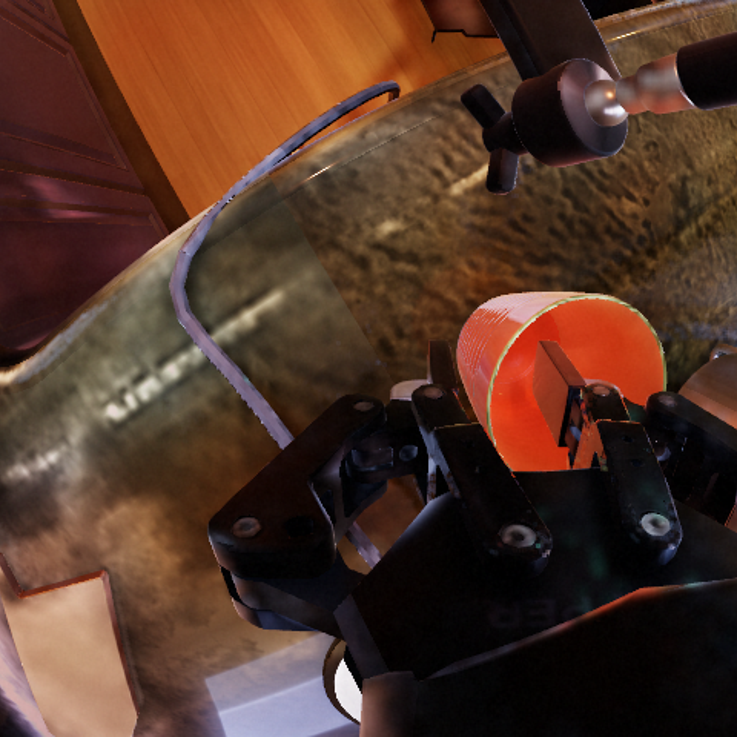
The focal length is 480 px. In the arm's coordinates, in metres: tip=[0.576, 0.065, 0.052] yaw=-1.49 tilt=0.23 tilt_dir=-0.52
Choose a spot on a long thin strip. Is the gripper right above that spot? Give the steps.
Long thin strip: pixel (380, 88)
Where the gripper would land: (470, 348)
Error right in the image ≈ -0.030 m
Error up in the image ≈ 0.134 m
Image right, in the arm's axes = (cos(yaw), sin(yaw)) = (cos(-1.49), sin(-1.49)) = (0.081, -0.997)
Image up, in the arm's axes = (-sin(yaw), cos(yaw)) = (0.997, 0.081)
Move = error right × image right + error up × image up = -0.030 × (0.081, -0.997) + 0.134 × (0.997, 0.081) = (0.131, 0.041) m
Goal = tip + move = (0.576, 0.065) + (0.131, 0.041) = (0.707, 0.106) m
Length of the move = √(0.131² + 0.041²) = 0.137 m
Lined up (within 0.02 m)? 0.137 ≥ 0.02, so no
